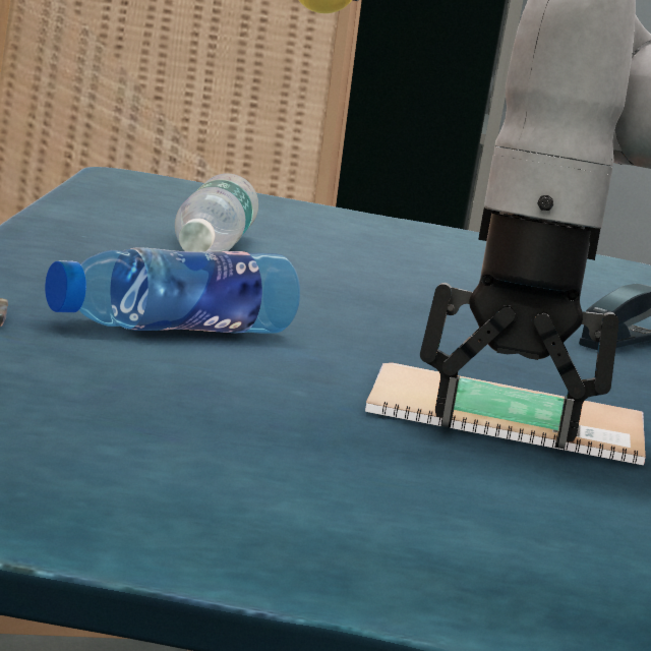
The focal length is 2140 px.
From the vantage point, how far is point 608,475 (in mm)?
1553

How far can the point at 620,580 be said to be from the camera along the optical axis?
1.318 metres

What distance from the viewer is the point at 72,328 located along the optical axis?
1.721 meters

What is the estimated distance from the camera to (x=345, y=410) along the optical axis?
5.282 feet

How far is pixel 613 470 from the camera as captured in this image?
156.9 centimetres

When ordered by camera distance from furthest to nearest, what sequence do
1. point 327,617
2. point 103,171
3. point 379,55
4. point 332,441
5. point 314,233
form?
1. point 379,55
2. point 103,171
3. point 314,233
4. point 332,441
5. point 327,617

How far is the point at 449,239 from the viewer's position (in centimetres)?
243.7

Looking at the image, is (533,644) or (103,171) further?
(103,171)

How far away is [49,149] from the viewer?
2663mm

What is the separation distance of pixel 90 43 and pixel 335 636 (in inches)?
63.17

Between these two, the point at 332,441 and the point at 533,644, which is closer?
the point at 533,644

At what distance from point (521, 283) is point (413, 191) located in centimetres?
181.8

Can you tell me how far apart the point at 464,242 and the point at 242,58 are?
451mm

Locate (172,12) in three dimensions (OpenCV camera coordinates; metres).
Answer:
(-0.191, -0.390, 2.664)

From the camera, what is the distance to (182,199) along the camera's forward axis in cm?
240.0

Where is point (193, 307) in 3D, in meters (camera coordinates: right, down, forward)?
(-0.107, -0.014, 1.738)
